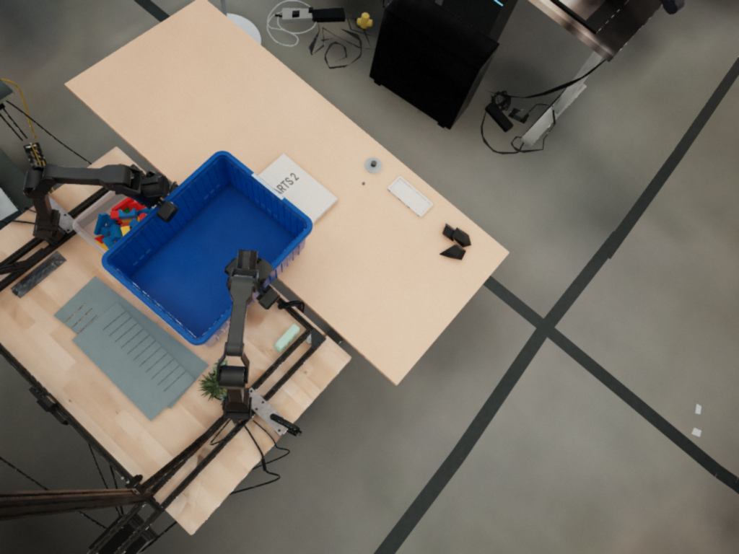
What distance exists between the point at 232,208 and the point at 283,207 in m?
0.28

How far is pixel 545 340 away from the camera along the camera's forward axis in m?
2.93

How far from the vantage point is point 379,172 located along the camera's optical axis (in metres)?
2.23

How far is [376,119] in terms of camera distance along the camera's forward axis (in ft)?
10.79

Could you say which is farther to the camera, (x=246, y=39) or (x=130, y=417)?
(x=246, y=39)

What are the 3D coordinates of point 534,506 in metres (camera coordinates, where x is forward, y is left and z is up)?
(2.612, -0.806, -1.123)

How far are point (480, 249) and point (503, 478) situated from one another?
1216 mm

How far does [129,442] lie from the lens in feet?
5.66

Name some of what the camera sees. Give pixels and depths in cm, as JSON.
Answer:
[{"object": "dark rectangular strip", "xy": [46, 266], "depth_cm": 186.4}, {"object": "clear plastic box", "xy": [111, 199], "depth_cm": 187.4}, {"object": "grey slotted divider", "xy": [106, 297], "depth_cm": 187.0}]

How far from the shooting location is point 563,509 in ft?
8.62

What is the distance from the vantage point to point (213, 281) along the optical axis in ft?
6.35

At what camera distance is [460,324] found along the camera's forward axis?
9.490 ft

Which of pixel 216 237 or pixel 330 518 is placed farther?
pixel 330 518

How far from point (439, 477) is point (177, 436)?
1.36 m

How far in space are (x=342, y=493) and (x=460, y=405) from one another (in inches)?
28.75

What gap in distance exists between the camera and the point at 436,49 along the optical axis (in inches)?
113.55

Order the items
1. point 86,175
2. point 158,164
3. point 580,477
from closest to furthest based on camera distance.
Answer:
point 86,175 < point 158,164 < point 580,477

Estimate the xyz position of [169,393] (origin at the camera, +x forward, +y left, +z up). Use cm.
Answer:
(179.1, 67.1, -39.0)
